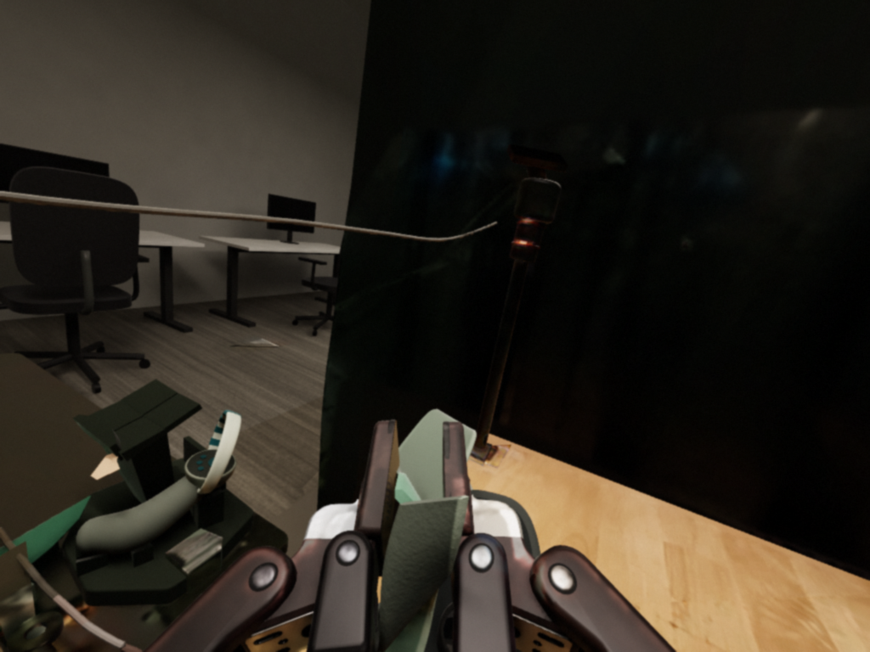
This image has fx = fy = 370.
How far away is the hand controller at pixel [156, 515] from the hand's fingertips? Approximately 40.9 cm.
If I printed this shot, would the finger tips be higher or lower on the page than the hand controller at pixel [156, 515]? Higher.
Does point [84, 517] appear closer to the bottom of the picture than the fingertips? Yes.
